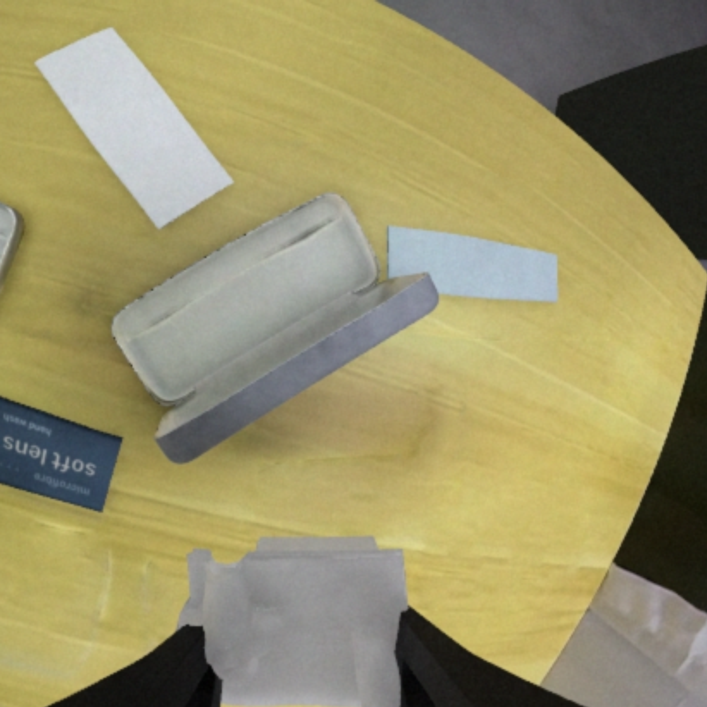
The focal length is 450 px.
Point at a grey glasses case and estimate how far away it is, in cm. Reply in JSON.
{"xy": [174, 339], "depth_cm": 25.7}
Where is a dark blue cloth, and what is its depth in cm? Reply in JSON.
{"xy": [47, 439], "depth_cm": 24.7}
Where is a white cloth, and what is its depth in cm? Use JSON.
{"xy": [324, 620], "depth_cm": 9.6}
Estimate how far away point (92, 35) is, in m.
0.19
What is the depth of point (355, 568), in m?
0.09
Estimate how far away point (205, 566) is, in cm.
9.1
